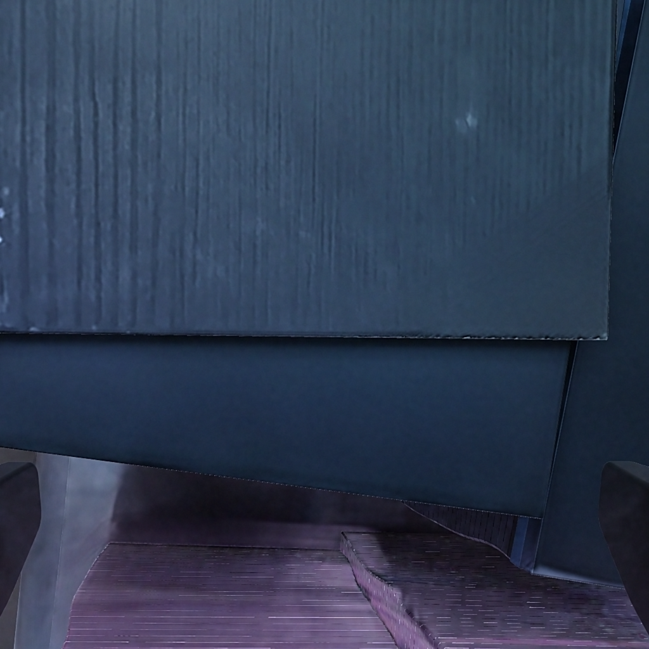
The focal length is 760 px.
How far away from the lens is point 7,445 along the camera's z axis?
179mm

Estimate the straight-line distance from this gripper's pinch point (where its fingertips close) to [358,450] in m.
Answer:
0.071

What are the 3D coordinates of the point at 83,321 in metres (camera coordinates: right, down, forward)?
(-0.055, -0.001, 0.174)

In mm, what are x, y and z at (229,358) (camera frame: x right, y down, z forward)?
(-23, 8, 184)

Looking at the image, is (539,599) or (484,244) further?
(539,599)

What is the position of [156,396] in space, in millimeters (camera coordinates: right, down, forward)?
(-41, 17, 183)

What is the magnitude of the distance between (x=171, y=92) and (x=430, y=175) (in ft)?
0.209

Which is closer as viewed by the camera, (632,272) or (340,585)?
(632,272)

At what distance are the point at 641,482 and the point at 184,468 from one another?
113 millimetres

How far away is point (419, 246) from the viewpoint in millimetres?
182

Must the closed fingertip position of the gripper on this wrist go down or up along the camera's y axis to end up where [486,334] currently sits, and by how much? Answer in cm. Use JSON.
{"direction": "up", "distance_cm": 2.4}

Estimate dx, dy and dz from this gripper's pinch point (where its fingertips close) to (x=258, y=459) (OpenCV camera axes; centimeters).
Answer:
(-1.5, 0.6, 6.8)

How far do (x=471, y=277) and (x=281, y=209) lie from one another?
1.92 inches

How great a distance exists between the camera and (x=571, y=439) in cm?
21.3

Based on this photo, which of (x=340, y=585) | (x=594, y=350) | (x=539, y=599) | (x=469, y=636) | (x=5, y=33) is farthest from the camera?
(x=340, y=585)

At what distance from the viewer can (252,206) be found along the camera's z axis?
17.7 centimetres

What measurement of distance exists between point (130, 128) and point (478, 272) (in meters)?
0.089

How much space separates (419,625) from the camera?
13.93 inches

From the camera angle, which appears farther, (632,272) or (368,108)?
(632,272)

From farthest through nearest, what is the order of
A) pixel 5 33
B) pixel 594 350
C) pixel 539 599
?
pixel 539 599 → pixel 594 350 → pixel 5 33

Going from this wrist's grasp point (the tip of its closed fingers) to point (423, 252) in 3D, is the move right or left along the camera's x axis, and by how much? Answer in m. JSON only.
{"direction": "right", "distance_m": 0.025}

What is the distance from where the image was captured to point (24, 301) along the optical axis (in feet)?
0.565

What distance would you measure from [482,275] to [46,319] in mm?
103

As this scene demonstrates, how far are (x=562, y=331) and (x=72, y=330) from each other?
0.117m

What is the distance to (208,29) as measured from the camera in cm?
17.5

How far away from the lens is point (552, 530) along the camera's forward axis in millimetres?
212

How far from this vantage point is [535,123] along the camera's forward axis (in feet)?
0.606
